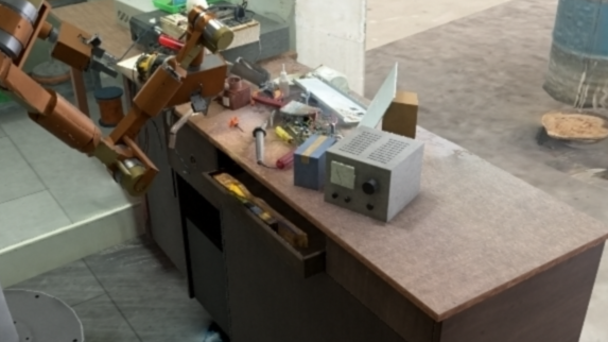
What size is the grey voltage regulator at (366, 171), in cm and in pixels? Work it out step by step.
Physical size: about 22.7 cm
Edge pixels: (324, 160), (420, 186)
Apparent size = sqrt((420 - 324)^2 + (186 - 160)^2) = 99 px
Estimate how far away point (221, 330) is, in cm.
250.3
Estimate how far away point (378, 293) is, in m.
1.502
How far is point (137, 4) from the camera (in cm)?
260.9
